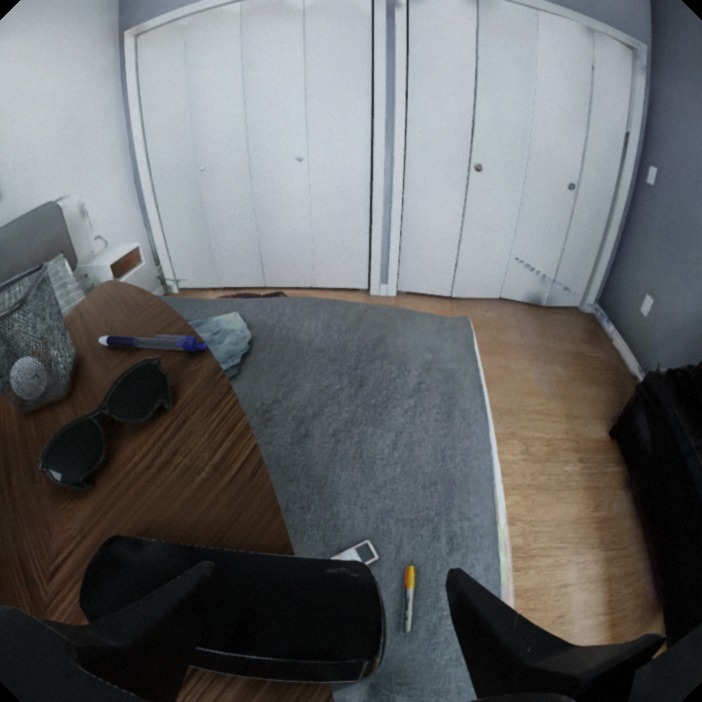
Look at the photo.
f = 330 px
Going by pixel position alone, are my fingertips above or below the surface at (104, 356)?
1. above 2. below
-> 2. below
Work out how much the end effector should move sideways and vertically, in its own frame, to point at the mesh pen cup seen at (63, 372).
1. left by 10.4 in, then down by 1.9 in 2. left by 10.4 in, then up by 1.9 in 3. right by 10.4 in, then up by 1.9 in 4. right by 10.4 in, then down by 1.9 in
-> 2. left by 10.4 in, then up by 1.9 in
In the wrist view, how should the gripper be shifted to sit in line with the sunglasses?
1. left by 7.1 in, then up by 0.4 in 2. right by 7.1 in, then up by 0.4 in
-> 1. left by 7.1 in, then up by 0.4 in
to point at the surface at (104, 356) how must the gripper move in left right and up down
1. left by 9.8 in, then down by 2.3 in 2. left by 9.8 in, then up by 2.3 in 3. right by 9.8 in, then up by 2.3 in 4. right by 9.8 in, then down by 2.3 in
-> 2. left by 9.8 in, then up by 2.3 in
